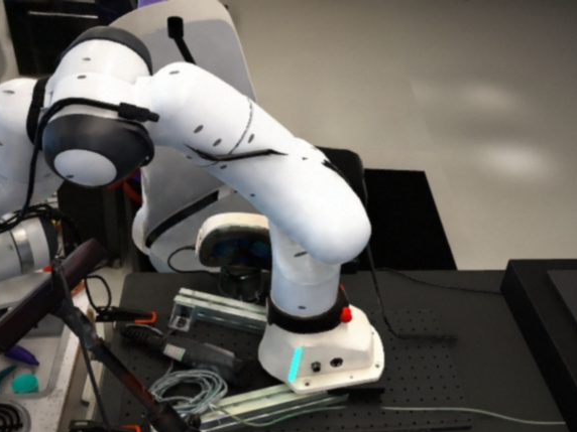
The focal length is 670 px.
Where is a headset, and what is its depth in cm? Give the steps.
Pixel: (236, 229)
Edges: (228, 266), (232, 212)
Size in pixels = √((232 − 228)² + (266 − 212)²) = 54 px
Physical size ≈ 11.1 cm
Distance = focal length × physical size / size in pixels = 670 × 11.1 / 54 = 137.7 cm
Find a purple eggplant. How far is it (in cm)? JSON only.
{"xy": [18, 355], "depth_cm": 143.5}
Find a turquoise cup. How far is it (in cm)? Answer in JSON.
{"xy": [26, 386], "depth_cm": 136.0}
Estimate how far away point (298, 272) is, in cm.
103.8
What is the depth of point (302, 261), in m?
1.04
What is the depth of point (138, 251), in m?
2.31
